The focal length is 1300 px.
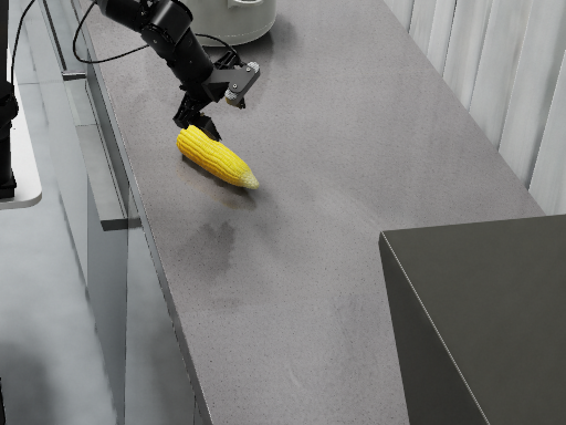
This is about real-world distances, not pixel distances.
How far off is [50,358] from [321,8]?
40.53 inches

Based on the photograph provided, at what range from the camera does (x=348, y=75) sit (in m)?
2.430

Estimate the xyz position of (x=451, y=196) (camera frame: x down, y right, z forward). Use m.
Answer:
(-0.026, 0.275, 2.119)

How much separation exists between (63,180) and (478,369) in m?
2.090

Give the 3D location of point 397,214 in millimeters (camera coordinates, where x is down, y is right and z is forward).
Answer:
(3, 182, 2063)

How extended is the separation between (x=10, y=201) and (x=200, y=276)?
0.456 m

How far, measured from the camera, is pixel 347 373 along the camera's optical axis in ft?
5.708

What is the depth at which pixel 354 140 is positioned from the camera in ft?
7.349

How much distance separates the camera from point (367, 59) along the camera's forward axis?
2491 mm

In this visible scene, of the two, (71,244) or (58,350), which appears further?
(71,244)

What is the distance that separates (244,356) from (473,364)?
0.461 m

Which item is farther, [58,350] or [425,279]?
[58,350]

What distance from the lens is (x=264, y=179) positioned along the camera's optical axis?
6.932 ft

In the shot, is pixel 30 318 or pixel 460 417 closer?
pixel 460 417

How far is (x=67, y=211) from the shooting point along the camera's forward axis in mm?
3267

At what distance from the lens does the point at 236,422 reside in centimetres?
164.6

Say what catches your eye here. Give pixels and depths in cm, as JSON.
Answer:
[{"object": "yellow corn", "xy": [223, 168], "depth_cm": 207.1}]

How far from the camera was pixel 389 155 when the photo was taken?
220.8 cm
